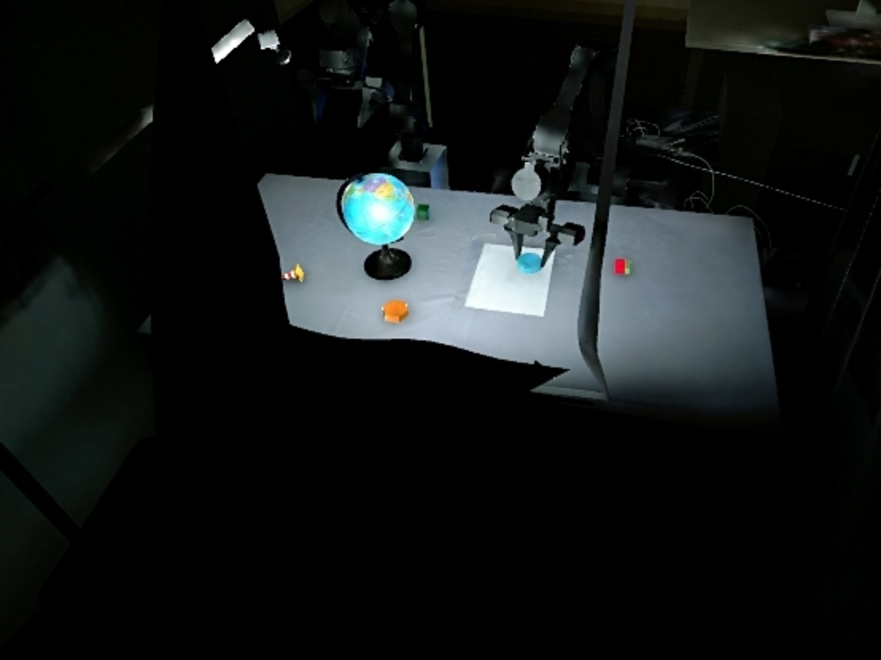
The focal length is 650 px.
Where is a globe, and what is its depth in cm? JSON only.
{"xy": [387, 210], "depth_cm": 122.8}
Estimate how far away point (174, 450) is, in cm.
52.8
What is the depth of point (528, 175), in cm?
115.6
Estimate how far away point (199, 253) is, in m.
0.688
